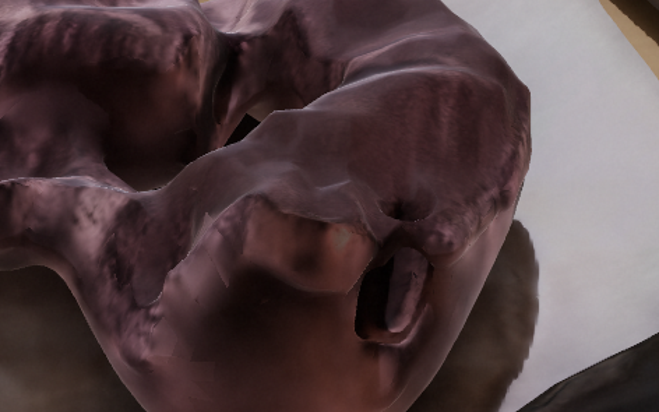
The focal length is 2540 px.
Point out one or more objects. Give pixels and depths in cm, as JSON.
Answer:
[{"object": "purple scrunchie", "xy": [334, 320], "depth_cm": 27.8}]

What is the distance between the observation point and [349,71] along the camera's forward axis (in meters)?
0.32

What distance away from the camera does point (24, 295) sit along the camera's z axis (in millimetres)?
318

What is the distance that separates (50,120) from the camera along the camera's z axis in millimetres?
314

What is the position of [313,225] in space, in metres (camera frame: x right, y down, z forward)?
(-0.002, 0.002, 0.275)

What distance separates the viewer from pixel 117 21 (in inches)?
12.49

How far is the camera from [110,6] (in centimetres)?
33.1

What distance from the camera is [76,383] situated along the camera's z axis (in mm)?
302

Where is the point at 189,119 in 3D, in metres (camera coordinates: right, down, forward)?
(-0.018, -0.011, 0.319)

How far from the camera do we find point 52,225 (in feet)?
0.97

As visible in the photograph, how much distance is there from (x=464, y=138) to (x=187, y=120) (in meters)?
0.04

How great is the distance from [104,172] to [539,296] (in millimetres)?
57

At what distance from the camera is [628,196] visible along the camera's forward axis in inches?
13.05

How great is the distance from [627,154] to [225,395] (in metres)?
0.08

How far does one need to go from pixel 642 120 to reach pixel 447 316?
2.48 inches
